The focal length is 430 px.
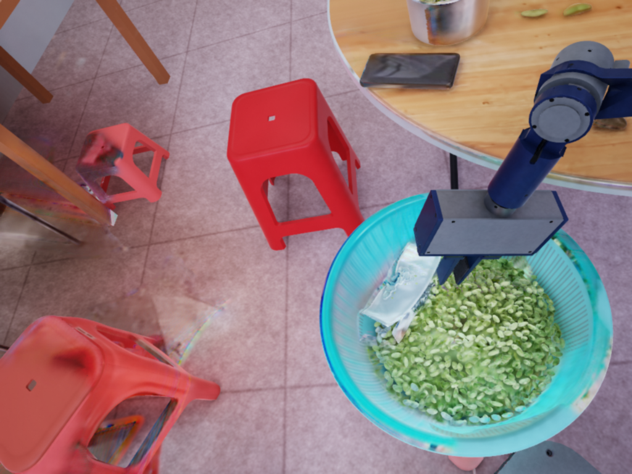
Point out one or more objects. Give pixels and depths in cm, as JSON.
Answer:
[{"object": "red plastic stool", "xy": [97, 379], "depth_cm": 96.6}, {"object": "black phone", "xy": [393, 65], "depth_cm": 74.6}, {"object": "white plastic bag", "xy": [400, 299], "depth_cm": 79.7}]

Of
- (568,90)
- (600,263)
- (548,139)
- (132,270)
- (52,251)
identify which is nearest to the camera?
(568,90)

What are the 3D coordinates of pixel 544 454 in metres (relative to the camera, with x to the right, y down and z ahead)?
(0.400, 0.382, 0.749)

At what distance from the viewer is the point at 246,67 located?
2096 mm

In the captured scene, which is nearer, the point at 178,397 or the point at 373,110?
the point at 178,397

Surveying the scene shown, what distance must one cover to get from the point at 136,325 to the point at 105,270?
323 millimetres

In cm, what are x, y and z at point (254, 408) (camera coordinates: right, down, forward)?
(-18.6, 51.8, 129.1)

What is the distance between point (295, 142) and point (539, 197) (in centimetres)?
74.5

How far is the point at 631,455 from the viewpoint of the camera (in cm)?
99.2

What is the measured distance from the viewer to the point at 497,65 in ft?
2.278

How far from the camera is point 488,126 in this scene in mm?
643

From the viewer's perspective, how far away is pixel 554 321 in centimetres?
72.9

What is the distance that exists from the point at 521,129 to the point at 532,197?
168 mm

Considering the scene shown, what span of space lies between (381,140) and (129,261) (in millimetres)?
1107

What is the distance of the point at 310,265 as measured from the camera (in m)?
1.471

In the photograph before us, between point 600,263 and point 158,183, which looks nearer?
point 600,263

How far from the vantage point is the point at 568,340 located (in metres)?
0.677

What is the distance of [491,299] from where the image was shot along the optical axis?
2.335 feet
